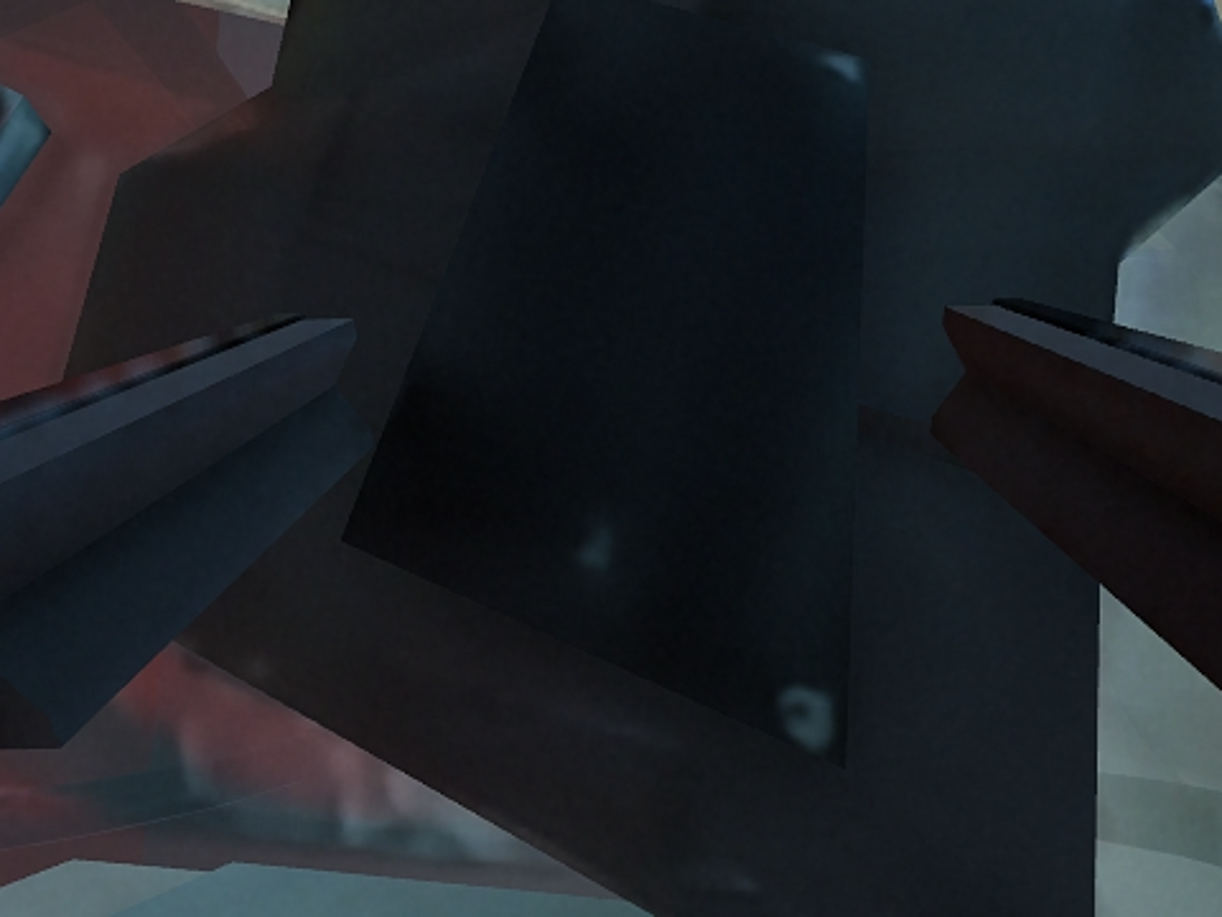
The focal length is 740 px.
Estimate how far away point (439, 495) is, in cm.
11.6
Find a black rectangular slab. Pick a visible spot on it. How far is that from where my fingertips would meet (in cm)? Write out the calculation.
Where the fingertips would meet: pixel (650, 354), depth ~ 13.0 cm
Black rectangular slab: pixel (711, 556), depth ~ 11.1 cm
Forward = object depth - fingertip depth = 11.1 - 13.0 = -1.9 cm
Right of the fingertips ~ 0.9 cm
Down from the fingertips ~ 3.3 cm
Distance = sqrt(forward**2 + right**2 + down**2) = sqrt((-1.9)**2 + 0.9**2 + 3.3**2) = 3.9 cm
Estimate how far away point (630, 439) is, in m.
0.116
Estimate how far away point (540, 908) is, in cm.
14.5
